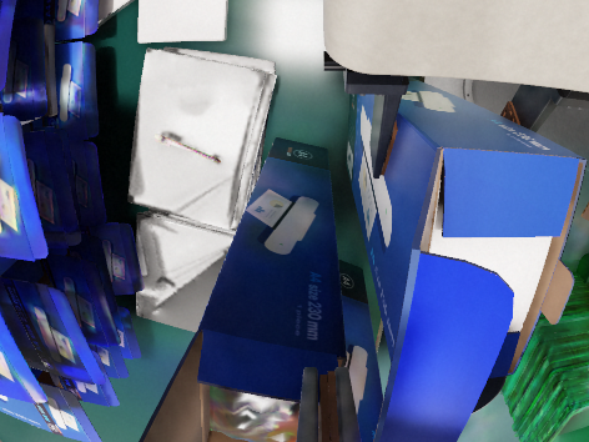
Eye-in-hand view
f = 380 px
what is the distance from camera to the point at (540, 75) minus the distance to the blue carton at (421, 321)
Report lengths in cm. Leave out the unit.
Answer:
4.9
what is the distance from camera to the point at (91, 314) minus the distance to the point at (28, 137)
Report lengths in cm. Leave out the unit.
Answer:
8.2
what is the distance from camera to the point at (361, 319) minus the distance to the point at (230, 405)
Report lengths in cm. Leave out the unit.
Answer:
24.5
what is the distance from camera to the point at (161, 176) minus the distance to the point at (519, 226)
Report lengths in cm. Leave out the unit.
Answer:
32.4
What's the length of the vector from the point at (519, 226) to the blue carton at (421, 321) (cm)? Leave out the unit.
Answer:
8.6
